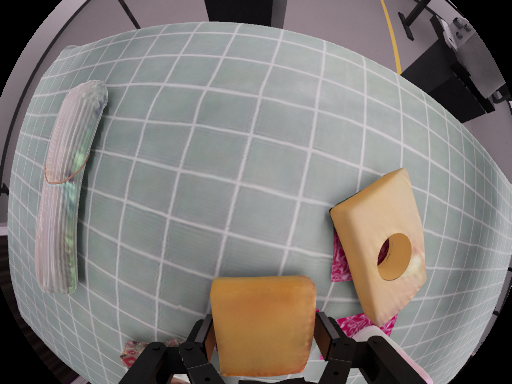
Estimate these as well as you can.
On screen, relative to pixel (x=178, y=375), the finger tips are higher.
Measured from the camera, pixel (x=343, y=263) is 0.132 m away.
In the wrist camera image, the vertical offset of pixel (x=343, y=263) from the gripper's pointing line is 0.045 m up.
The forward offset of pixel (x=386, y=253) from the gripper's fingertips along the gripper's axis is 0.009 m.
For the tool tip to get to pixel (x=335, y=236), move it 0.054 m to the right, 0.068 m up and 0.009 m forward.
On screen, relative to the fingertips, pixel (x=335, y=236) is higher.
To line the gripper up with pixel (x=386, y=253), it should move 0.108 m to the right and 0.048 m up.
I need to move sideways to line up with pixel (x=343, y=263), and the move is 0.063 m to the right.
